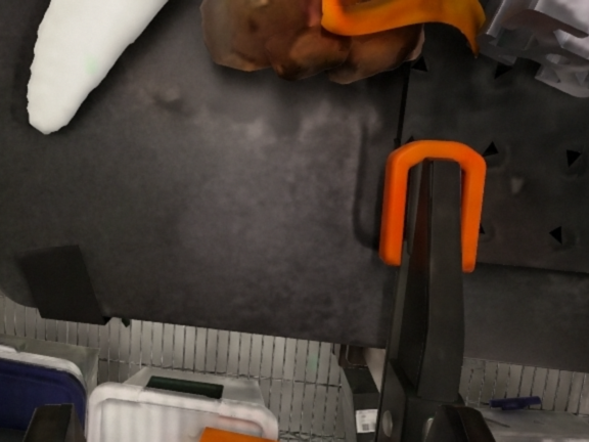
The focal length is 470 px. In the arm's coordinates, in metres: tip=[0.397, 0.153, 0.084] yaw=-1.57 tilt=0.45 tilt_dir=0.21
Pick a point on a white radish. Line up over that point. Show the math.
White radish: at (64, 46)
Spot straight below the gripper: (264, 292)
Gap right in the image ≈ -0.067 m
Gap up in the image ≈ 0.088 m
Image right, in the arm's axes = (cos(yaw), sin(yaw)) = (cos(-1.57), sin(-1.57)) = (0.001, -1.000)
Image up, in the arm's axes = (-sin(yaw), cos(yaw)) = (1.000, 0.001)
Move = gap right × image right + gap up × image up = -0.067 × (0.001, -1.000) + 0.088 × (1.000, 0.001) = (0.088, 0.067) m
Goal = tip + move = (0.397, 0.153) + (0.088, 0.067) = (0.485, 0.220) m
Length of the move = √(0.088² + 0.067²) = 0.111 m
Lined up to begin with (within 0.02 m)? 0.111 ≥ 0.02, so no
